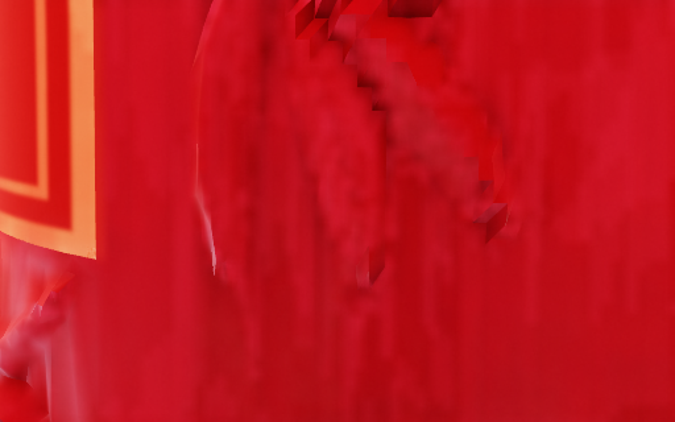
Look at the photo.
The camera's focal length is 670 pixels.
pixel x=161, y=249 depth estimate ... 1.5 inches
distance camera to pixel x=526, y=327 ... 1.4 inches
pixel x=646, y=214 depth (from camera) ... 1.4 inches
sensor-to-pixel x=272, y=400 distance ... 1.4 inches
distance from pixel x=274, y=5 to pixel x=646, y=214 ... 0.9 inches
pixel x=206, y=21 depth from viewpoint ... 1.4 inches
